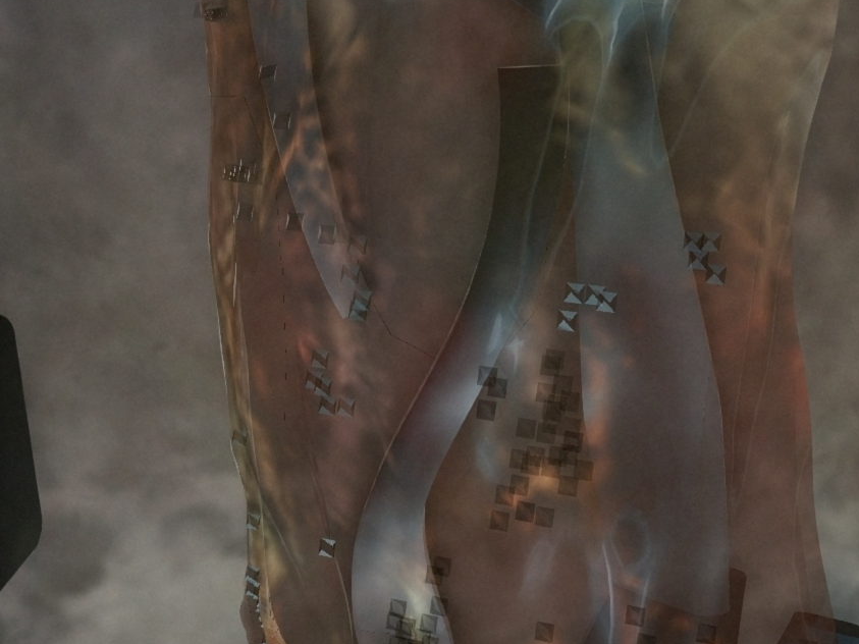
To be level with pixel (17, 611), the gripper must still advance 2.2cm.
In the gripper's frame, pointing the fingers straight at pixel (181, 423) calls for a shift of 4.2cm left and 1.5cm down.
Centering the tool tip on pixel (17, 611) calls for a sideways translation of 6.6cm left.
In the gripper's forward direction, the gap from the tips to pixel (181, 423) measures 2.2cm.
